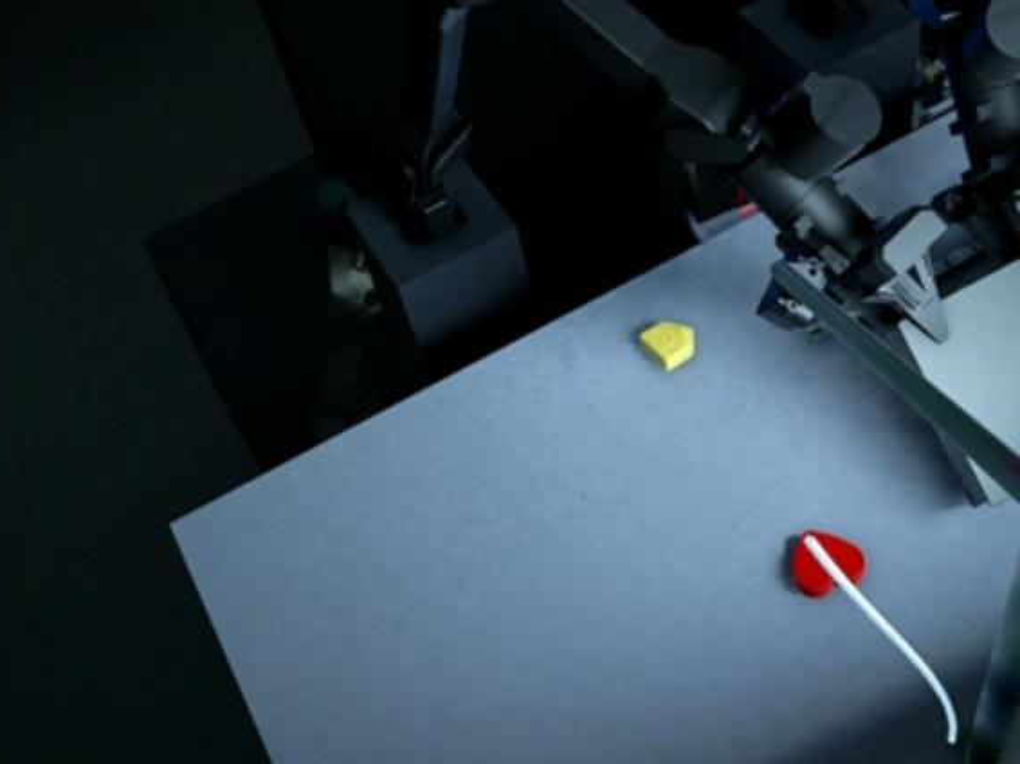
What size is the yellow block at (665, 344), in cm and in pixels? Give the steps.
Physical size ≈ 4.5 cm
Endpoints: (650, 355), (691, 328)
Apparent size = √((691 − 650)² + (355 − 328)²) = 49 px
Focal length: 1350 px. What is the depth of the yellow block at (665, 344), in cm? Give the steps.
Depth = focal length × physical size ÷ apparent size = 1350 × 4.5 ÷ 49 = 124.0 cm
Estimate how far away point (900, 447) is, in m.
1.148
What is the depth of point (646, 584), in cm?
112.4
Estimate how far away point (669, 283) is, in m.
1.307
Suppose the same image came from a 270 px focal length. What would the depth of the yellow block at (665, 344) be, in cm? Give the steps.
Depth = focal length × physical size ÷ apparent size = 270 × 4.5 ÷ 49 = 24.8 cm
